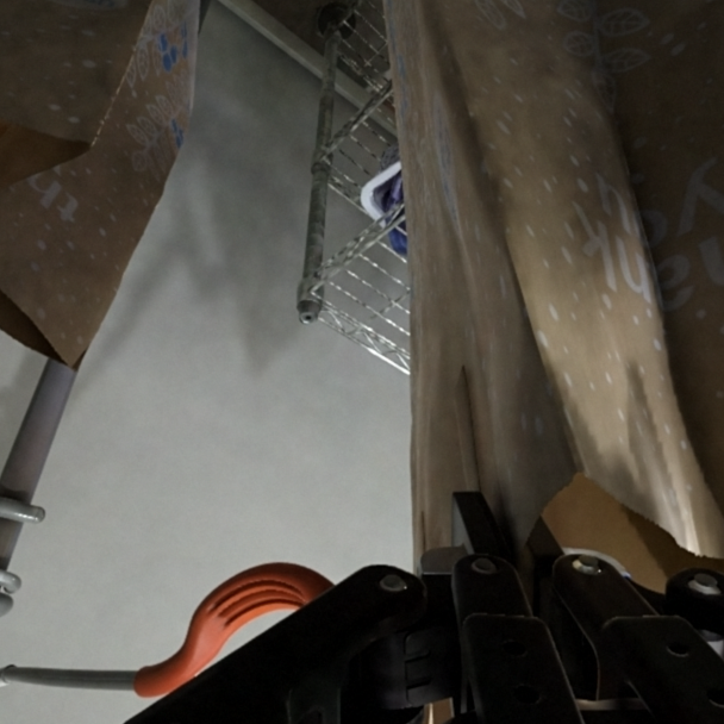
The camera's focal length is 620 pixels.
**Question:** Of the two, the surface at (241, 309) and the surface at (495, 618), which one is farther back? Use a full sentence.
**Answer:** From the camera's viewpoint, the farther of the surface at (241, 309) and the surface at (495, 618) is the surface at (241, 309).

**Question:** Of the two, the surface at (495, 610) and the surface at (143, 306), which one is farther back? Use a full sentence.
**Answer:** From the camera's viewpoint, the farther of the surface at (495, 610) and the surface at (143, 306) is the surface at (143, 306).

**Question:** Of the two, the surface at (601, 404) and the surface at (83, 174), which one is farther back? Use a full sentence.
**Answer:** From the camera's viewpoint, the farther of the surface at (601, 404) and the surface at (83, 174) is the surface at (83, 174).

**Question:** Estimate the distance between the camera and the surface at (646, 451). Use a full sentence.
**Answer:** The estimated depth of the surface at (646, 451) from the camera is 13.8 centimeters.

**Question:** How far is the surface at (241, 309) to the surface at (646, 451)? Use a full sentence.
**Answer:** The surface at (646, 451) lies at a distance from the surface at (241, 309) of about 84.7 centimeters.

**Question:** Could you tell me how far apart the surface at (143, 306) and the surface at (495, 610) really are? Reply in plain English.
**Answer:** Straight-line distance, the surface at (143, 306) to the surface at (495, 610): 79.1 centimeters.

